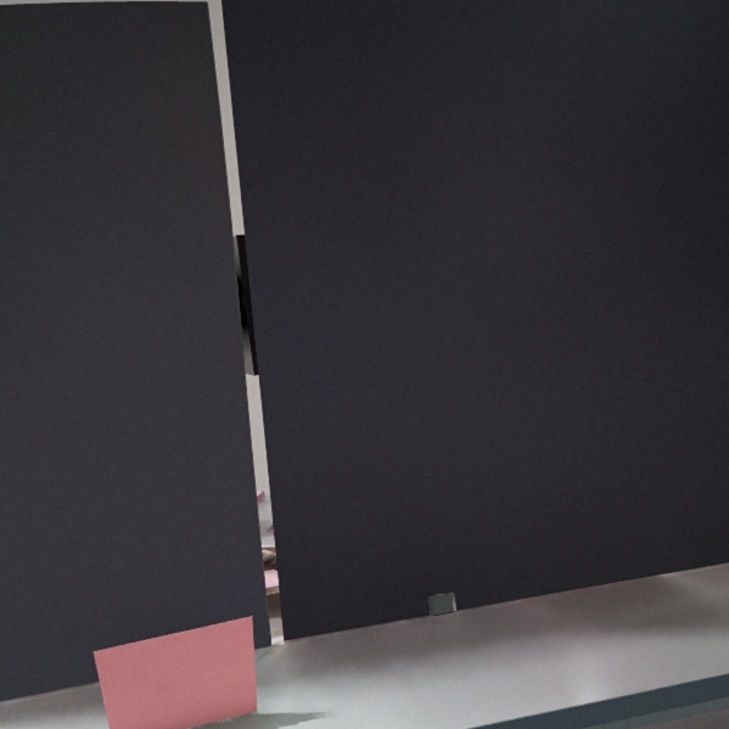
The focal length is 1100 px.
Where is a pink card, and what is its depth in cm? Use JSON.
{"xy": [180, 676], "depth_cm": 83.5}
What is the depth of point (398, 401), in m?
1.01
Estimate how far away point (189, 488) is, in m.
1.01
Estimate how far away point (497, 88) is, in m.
0.96
